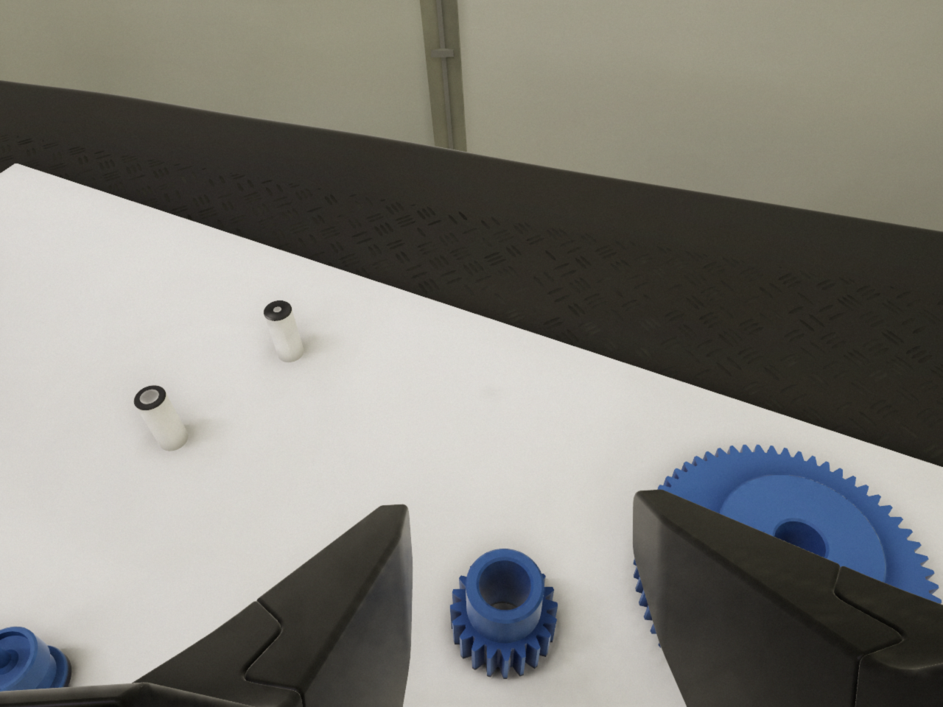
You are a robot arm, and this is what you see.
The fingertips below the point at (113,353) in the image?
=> yes
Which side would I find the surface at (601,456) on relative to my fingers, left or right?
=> right
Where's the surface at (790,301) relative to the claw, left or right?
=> right
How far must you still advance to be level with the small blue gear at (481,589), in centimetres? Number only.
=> 3.8
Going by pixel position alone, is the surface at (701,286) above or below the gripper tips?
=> above
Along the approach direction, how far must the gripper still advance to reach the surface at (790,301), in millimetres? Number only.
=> 131
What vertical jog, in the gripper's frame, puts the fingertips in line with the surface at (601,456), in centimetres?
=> down: 2.1
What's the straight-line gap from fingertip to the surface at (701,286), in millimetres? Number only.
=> 157
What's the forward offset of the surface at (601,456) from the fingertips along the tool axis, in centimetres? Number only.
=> 7.8
